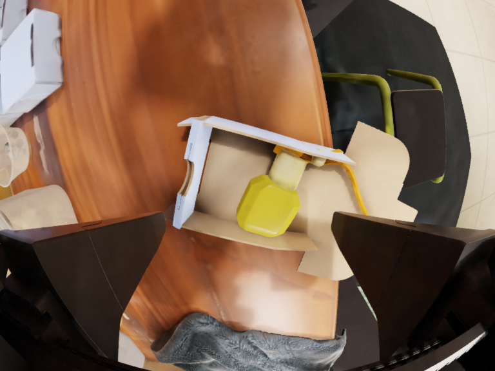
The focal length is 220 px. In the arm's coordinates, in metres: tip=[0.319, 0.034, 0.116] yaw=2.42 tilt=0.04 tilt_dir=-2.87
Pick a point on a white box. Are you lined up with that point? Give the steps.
White box: pixel (34, 84)
Spot straight below the gripper: (247, 194)
Gap right in the image: about -0.156 m
Gap up in the image: about 0.091 m
Image right, in the arm's axes = (cos(yaw), sin(yaw)) = (cos(2.42), sin(2.42)) = (-0.751, 0.661)
Image up, in the arm's axes = (-sin(yaw), cos(yaw)) = (-0.661, -0.751)
Move = gap right * image right + gap up * image up = -0.156 * (-0.751, 0.661) + 0.091 * (-0.661, -0.751) = (0.057, -0.171) m
New position = tip + move = (0.319, 0.034) + (0.057, -0.171) = (0.376, -0.137) m
Distance to move = sqrt(0.057^2 + (-0.171)^2) = 0.180 m
Lined up (within 0.02 m)? 0.180 >= 0.02, so no
